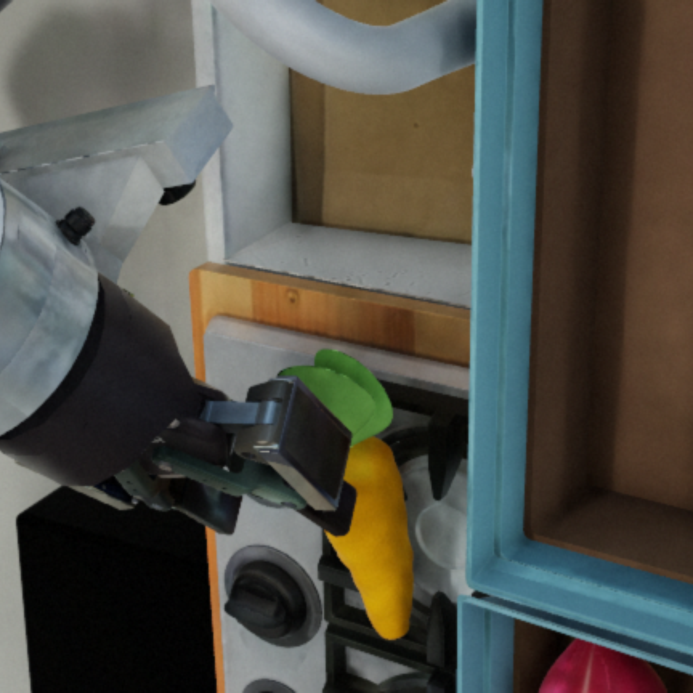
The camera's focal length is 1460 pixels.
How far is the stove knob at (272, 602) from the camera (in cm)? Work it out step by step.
True span: about 4.2 cm
Opposite edges: (232, 583), (306, 619)
Span in pixels = sqrt((306 - 232)^2 + (619 - 583)^2) = 82 px
Distance from the camera = focal length * true span / span in pixels = 1460 * 4.2 / 82 = 74.8 cm
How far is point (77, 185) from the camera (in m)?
0.536
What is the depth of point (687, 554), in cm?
48.8
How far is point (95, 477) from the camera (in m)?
0.534
